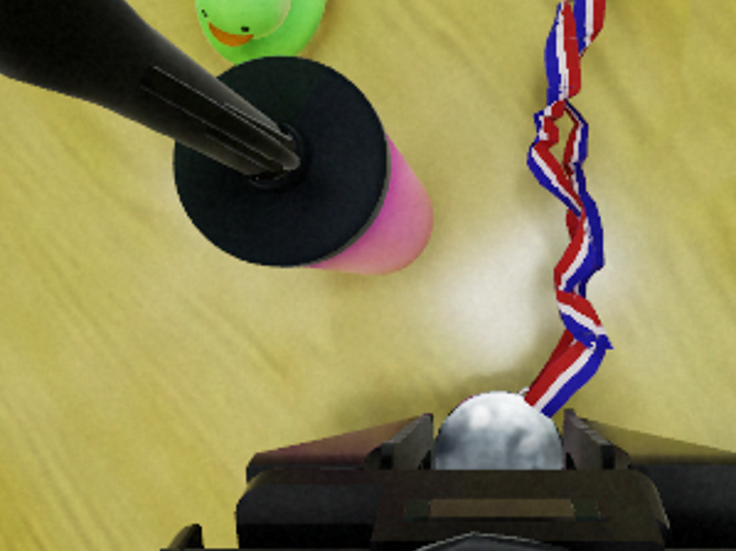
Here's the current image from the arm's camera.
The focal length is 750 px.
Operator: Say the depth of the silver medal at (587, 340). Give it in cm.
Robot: Approximately 19.3 centimetres.
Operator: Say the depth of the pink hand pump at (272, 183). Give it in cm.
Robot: Approximately 15.1 centimetres.
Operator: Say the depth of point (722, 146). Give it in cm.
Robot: Approximately 26.2 centimetres.
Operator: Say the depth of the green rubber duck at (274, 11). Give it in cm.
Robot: Approximately 25.8 centimetres.
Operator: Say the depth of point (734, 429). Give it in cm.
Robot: Approximately 26.0 centimetres.
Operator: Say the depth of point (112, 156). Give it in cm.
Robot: Approximately 30.2 centimetres.
